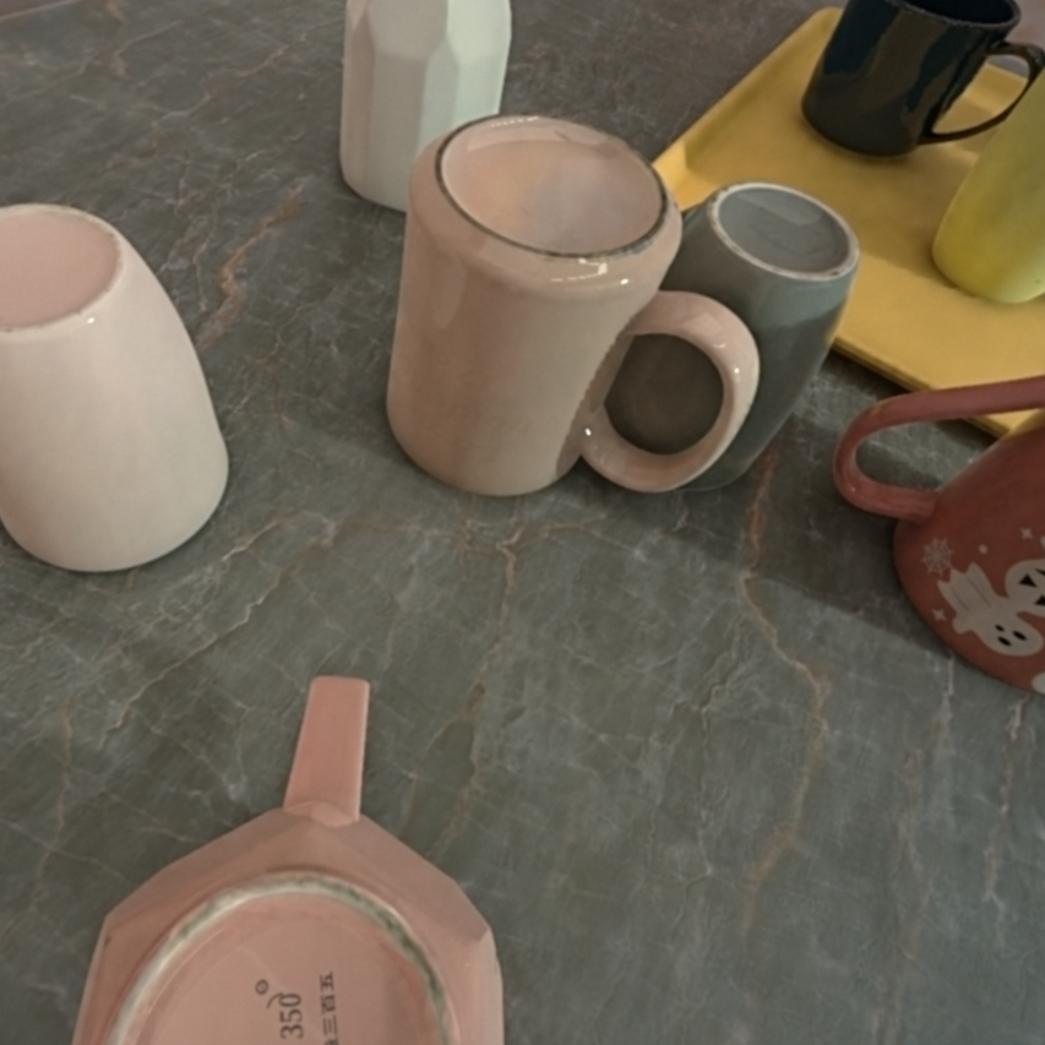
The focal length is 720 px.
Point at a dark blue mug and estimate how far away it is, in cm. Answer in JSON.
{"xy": [892, 27], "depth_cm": 40.9}
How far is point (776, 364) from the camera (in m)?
0.247
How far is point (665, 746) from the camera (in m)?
0.242
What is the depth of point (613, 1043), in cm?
19.5
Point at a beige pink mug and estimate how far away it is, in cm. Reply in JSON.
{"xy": [528, 292], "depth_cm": 20.3}
